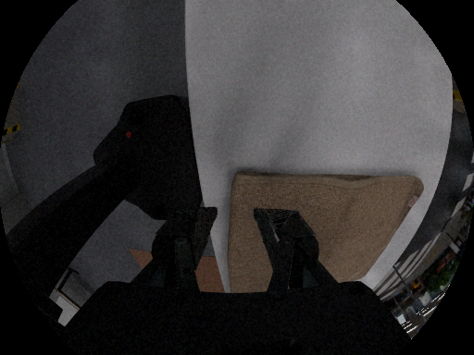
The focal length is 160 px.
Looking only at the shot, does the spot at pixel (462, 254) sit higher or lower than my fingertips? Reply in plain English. The spot at pixel (462, 254) is lower in the shot.
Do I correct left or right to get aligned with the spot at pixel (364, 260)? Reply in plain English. To grasp the spot at pixel (364, 260), the jaws have to slide right.
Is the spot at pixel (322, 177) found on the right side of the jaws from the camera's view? Yes
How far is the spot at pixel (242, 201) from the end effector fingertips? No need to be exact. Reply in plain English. From the fingertips, the distance to the spot at pixel (242, 201) comes to 1 inch.
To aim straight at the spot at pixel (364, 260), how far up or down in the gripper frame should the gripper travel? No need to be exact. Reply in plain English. In the tool frame, the up-or-down offset from the tool line to the spot at pixel (364, 260) is 7 inches down.
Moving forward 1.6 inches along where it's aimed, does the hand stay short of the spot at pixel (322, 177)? No
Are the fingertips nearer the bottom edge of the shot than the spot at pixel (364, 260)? No.
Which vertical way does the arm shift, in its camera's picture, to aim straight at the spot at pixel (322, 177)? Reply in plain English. To face the spot at pixel (322, 177) head-on, the arm should shift in its camera frame up.
